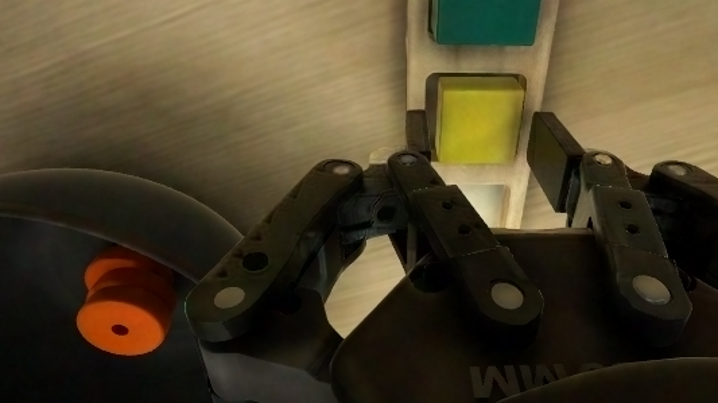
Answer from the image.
* **end effector tip to the surface at (376, 103) distance:** 4.6cm
* **TCP lateral offset to the surface at (301, 136):** 7.3cm left
* **Cam-frame fingertip up/down to face the surface at (482, 163):** Down
* **the surface at (301, 136) along-axis offset from fingertips:** 2.2cm
* **side offset from the jaws to the surface at (482, 163):** 0.6cm right
